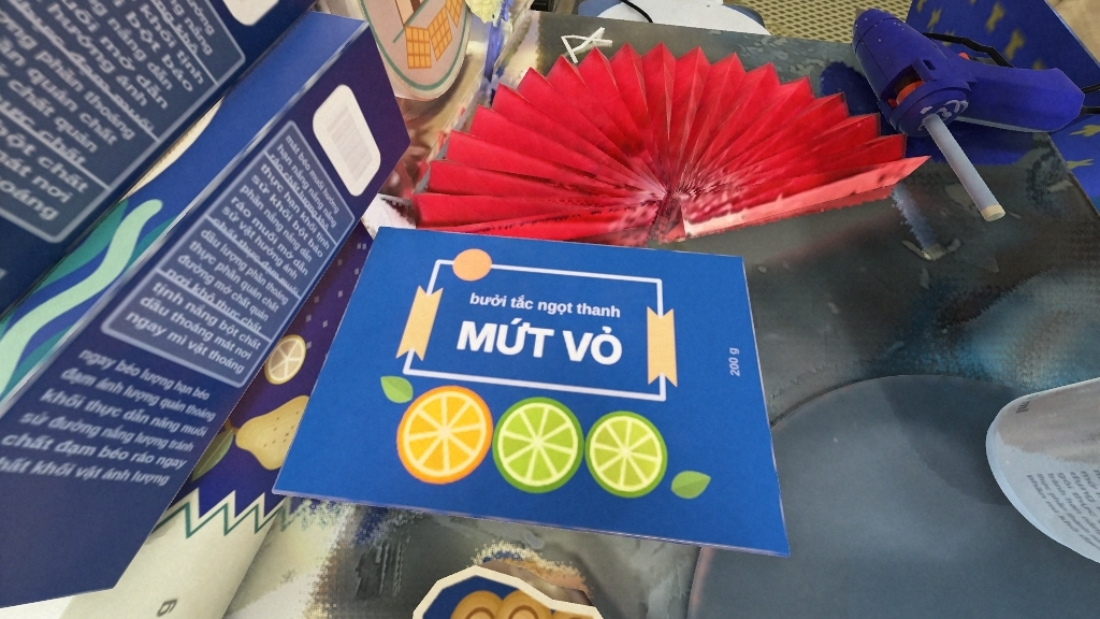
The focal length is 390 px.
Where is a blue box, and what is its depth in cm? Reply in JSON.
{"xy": [447, 353], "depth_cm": 12.6}
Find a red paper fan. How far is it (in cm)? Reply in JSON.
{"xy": [702, 134], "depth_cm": 22.7}
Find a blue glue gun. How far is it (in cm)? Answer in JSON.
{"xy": [915, 75], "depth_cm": 24.2}
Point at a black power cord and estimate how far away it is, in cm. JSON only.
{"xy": [973, 44], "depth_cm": 29.5}
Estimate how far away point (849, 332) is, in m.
0.19
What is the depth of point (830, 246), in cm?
20.9
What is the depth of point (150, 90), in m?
0.08
